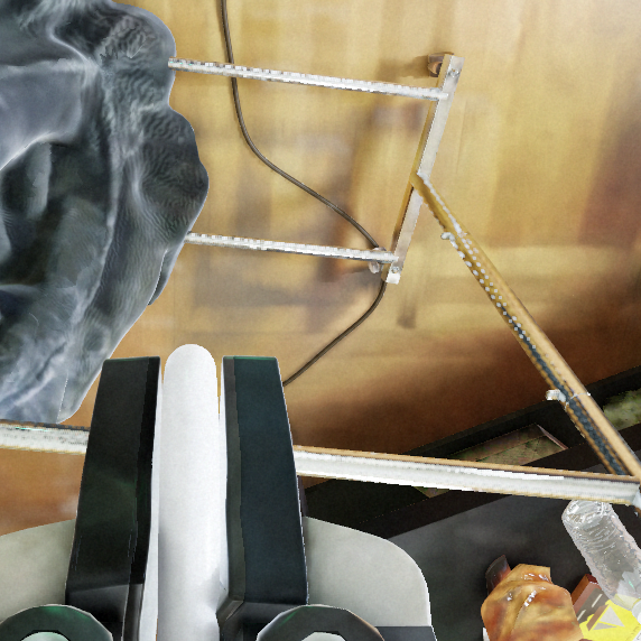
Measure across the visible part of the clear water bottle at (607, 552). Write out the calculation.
Physical size ≈ 6.6 cm
Edges: (588, 565), (633, 537)
Size in pixels = √((633 - 588)² + (565 - 537)²) = 53 px
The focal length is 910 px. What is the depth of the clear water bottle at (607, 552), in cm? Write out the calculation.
Distance = focal length × physical size / size in pixels = 910 × 6.6 / 53 = 113.3 cm
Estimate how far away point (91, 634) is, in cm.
7.6
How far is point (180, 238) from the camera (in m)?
1.359
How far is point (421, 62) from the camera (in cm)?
139.3
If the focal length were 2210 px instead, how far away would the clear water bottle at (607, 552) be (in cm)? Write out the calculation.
Distance = focal length × physical size / size in pixels = 2210 × 6.6 / 53 = 275.2 cm
